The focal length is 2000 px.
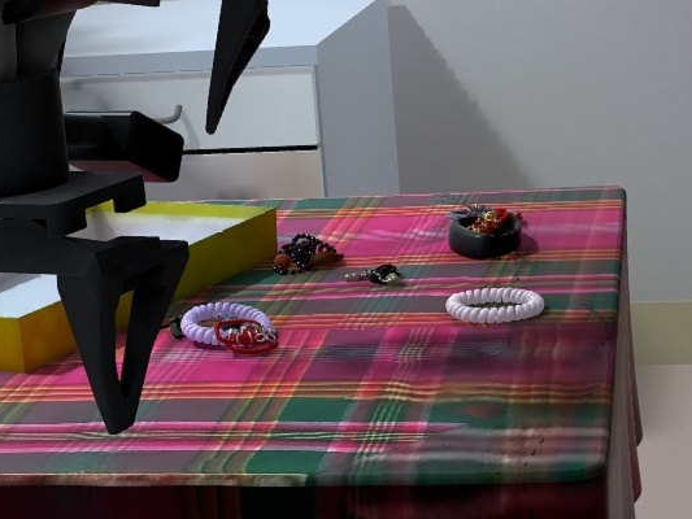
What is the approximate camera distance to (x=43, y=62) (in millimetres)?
807

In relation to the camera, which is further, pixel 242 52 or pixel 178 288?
pixel 178 288

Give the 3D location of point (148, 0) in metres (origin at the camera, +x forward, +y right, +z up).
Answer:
(1.137, -0.112, 0.147)

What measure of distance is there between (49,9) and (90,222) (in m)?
0.681

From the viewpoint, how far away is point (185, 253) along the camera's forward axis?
81.5cm

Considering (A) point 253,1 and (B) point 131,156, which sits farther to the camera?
(A) point 253,1

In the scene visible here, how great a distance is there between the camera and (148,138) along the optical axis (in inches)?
34.37

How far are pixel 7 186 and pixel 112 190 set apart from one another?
4.1cm

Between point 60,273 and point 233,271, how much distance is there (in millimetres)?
564

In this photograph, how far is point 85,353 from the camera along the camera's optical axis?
0.788 m

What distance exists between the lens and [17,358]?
1.145 meters

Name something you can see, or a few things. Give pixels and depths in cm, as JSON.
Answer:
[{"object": "white spiral hair tie", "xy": [460, 300], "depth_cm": 120.9}, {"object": "red braided cord accessory", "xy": [486, 222], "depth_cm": 135.7}, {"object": "dark beaded accessory", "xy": [303, 256], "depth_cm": 134.1}]

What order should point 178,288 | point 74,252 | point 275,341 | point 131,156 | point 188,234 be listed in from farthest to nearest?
point 188,234 > point 178,288 > point 275,341 > point 131,156 > point 74,252

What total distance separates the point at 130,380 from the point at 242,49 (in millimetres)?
358

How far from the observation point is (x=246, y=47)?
1.130 meters

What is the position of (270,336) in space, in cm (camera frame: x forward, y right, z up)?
(115.0, -4.3, -4.4)

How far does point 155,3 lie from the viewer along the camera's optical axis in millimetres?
1141

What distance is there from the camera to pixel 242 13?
1083 millimetres
